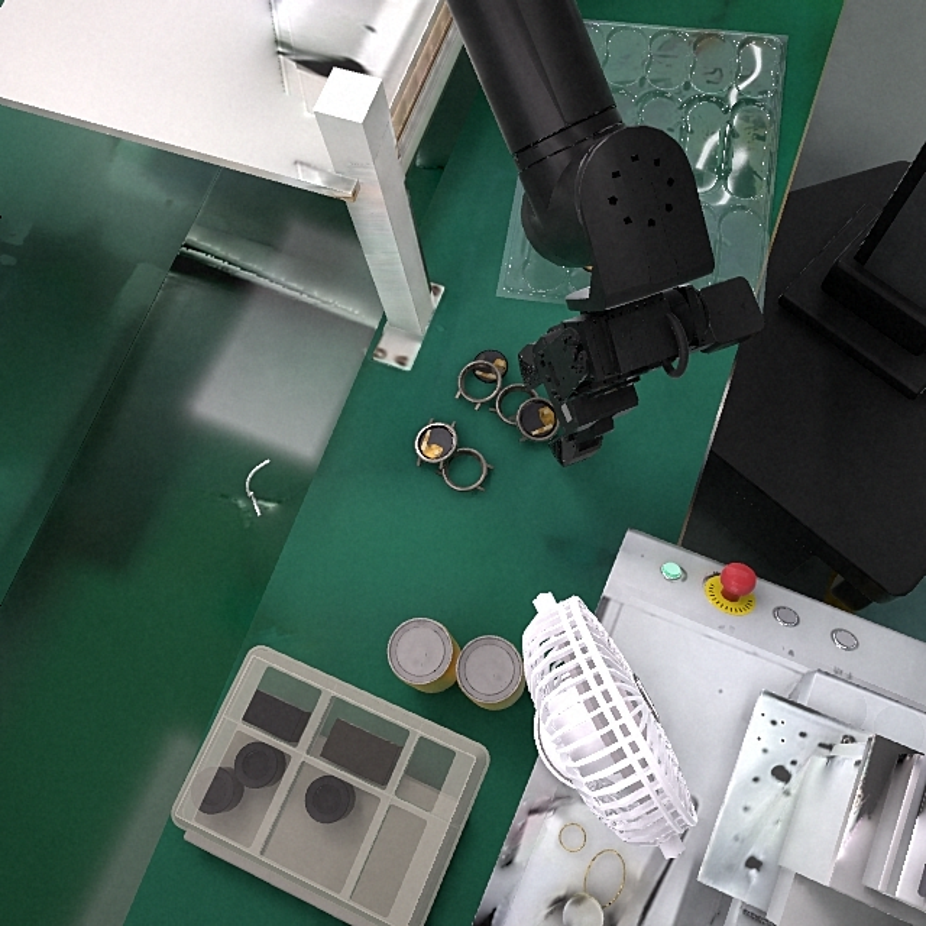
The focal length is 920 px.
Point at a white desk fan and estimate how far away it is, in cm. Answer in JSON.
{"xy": [602, 708], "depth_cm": 50.0}
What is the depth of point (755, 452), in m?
1.36
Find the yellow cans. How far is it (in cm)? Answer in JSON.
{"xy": [427, 657], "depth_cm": 76.8}
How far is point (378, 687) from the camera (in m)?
0.85
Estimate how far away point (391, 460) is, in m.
0.92
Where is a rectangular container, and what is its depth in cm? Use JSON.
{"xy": [282, 738], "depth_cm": 77.7}
